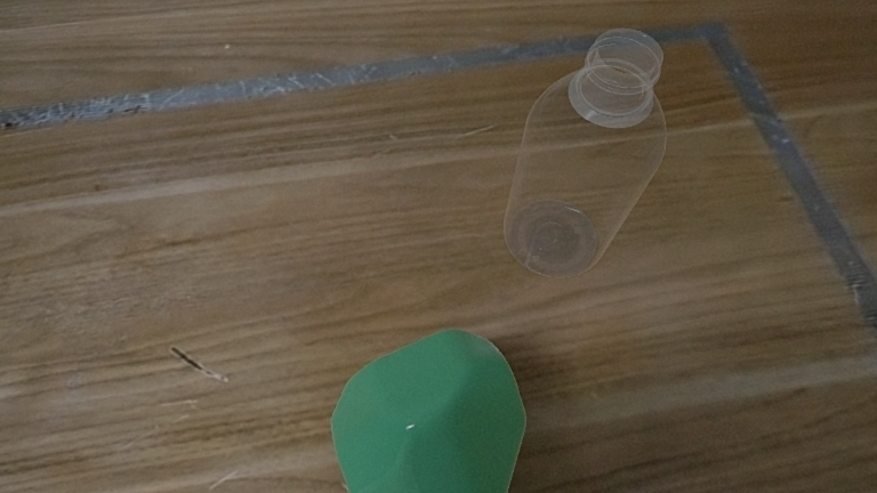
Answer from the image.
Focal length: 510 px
### What width must the gripper clear to close on the clear bottle (inches)?
~2.3 inches

### Ranking the green faceted block and the clear bottle by distance from the camera, which comes out farther?
The clear bottle

